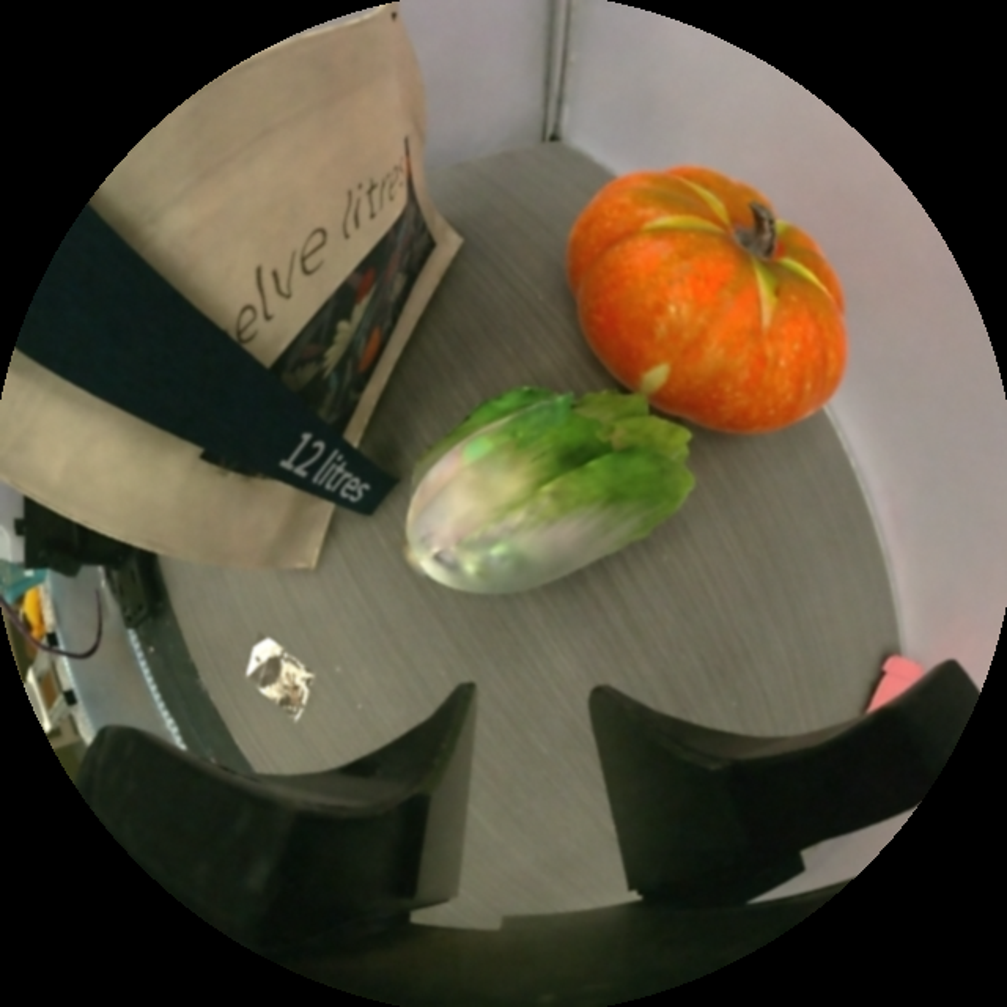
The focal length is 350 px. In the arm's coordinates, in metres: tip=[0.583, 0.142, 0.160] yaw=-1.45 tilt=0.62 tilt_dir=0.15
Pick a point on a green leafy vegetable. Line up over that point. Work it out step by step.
Green leafy vegetable: at (532, 527)
Where the gripper would land: (523, 616)
Offset right in the image ≈ 0.001 m
Offset up in the image ≈ 0.057 m
Image right, in the arm's axes = (cos(yaw), sin(yaw)) = (cos(-1.45), sin(-1.45)) = (0.121, -0.993)
Image up, in the arm's axes = (-sin(yaw), cos(yaw)) = (0.993, 0.121)
Move = offset right · image right + offset up · image up = 0.001 · (0.121, -0.993) + 0.057 · (0.993, 0.121) = (0.057, 0.006) m
Goal = tip + move = (0.583, 0.142) + (0.057, 0.006) = (0.640, 0.148) m
Distance to move = √(0.057² + 0.006²) = 0.057 m
Lined up to begin with (within 0.02 m)? 0.057 ≥ 0.02, so no
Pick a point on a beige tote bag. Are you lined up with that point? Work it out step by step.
Beige tote bag: at (315, 221)
Where the gripper would land: (523, 616)
Offset right in the image ≈ -0.073 m
Offset up in the image ≈ 0.150 m
Image right, in the arm's axes = (cos(yaw), sin(yaw)) = (cos(-1.45), sin(-1.45)) = (0.121, -0.993)
Image up, in the arm's axes = (-sin(yaw), cos(yaw)) = (0.993, 0.121)
Move = offset right · image right + offset up · image up = -0.073 · (0.121, -0.993) + 0.150 · (0.993, 0.121) = (0.140, 0.091) m
Goal = tip + move = (0.583, 0.142) + (0.140, 0.091) = (0.723, 0.233) m
Distance to move = √(0.140² + 0.091²) = 0.167 m
Lined up (within 0.02 m)? 0.167 ≥ 0.02, so no
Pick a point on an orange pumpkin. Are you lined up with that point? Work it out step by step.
Orange pumpkin: at (711, 263)
Where the gripper would land: (523, 616)
Offset right in the image ≈ 0.100 m
Offset up in the image ≈ 0.193 m
Image right, in the arm's axes = (cos(yaw), sin(yaw)) = (cos(-1.45), sin(-1.45)) = (0.121, -0.993)
Image up, in the arm's axes = (-sin(yaw), cos(yaw)) = (0.993, 0.121)
Move = offset right · image right + offset up · image up = 0.100 · (0.121, -0.993) + 0.193 · (0.993, 0.121) = (0.204, -0.076) m
Goal = tip + move = (0.583, 0.142) + (0.204, -0.076) = (0.787, 0.066) m
Distance to move = √(0.204² + (-0.076)²) = 0.218 m
Lined up (within 0.02 m)? 0.218 ≥ 0.02, so no
